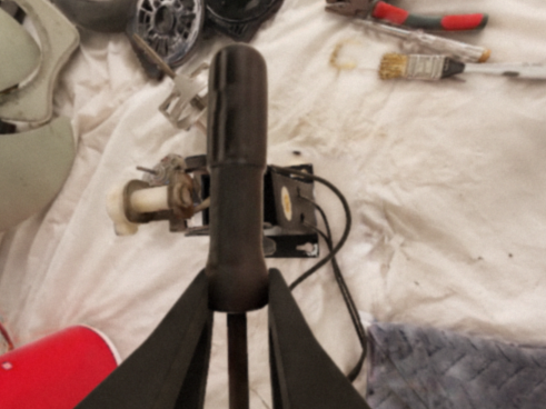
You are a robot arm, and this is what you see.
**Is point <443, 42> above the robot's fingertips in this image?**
Yes

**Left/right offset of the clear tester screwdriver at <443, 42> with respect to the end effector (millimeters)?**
Right 194 mm

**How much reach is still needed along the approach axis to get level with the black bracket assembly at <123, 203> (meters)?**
Around 0.098 m

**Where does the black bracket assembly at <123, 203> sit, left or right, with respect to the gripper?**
Left

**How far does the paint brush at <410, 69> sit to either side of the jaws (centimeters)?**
Right 16.7 cm

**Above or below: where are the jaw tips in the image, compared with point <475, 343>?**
Above

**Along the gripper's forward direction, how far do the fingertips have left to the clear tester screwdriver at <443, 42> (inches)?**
Around 10.8 in

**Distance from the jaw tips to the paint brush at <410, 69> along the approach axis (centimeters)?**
Around 27.1 cm

